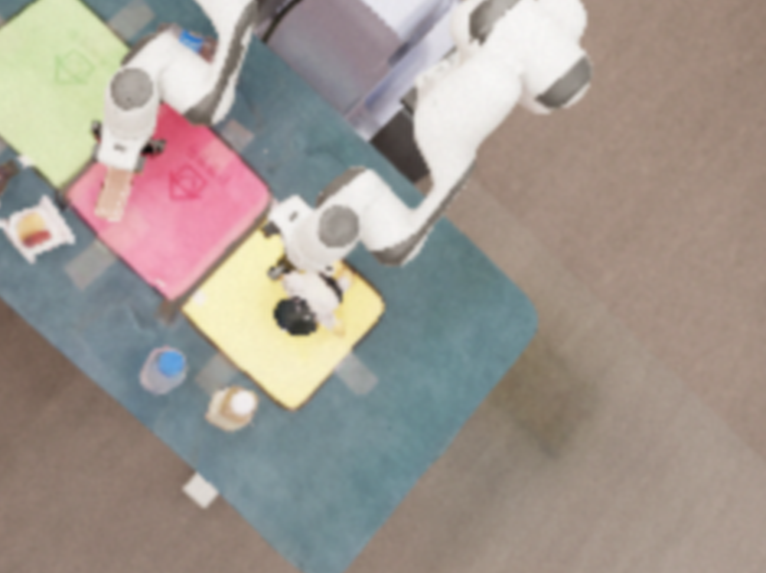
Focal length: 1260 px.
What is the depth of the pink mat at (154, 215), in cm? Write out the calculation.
Real span: about 44.2 cm
Opposite edges: (75, 285), (250, 132)
Apparent span = sqrt((250 - 75)^2 + (285 - 132)^2) = 232 px
Depth = focal length * real span / apparent span = 1260 * 44.2 / 232 = 240.1 cm
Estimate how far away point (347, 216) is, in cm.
201.0
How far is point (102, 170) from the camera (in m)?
2.334
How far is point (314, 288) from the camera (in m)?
2.352
